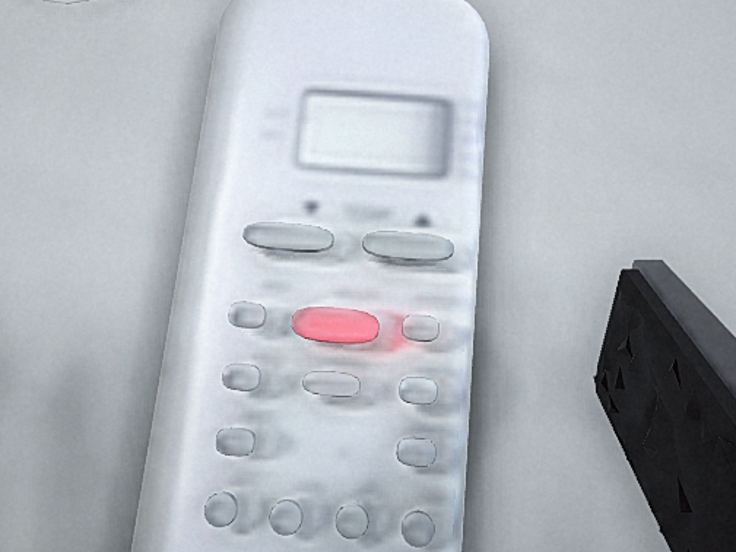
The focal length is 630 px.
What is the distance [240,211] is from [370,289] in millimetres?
26

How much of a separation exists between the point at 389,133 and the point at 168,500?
7.0cm

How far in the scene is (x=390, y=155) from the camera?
11.0cm

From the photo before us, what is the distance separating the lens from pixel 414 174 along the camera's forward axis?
0.359 ft

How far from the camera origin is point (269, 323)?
0.10 m

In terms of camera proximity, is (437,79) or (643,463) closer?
(643,463)

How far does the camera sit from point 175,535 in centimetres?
9.8

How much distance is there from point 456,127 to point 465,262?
0.080ft

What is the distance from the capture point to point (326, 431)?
101 millimetres

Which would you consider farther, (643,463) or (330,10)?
(330,10)

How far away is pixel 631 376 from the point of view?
0.278ft

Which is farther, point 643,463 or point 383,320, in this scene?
point 383,320

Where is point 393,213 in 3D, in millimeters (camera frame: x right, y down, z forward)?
(4, -11, 108)

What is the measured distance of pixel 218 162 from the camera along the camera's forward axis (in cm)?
11.0

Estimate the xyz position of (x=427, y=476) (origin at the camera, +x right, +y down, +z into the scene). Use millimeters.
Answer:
(9, 31, 99)

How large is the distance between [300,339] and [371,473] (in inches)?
0.95

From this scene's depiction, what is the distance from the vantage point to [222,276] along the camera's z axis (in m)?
0.11

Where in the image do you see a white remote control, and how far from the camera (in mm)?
(262, 526), 98 mm
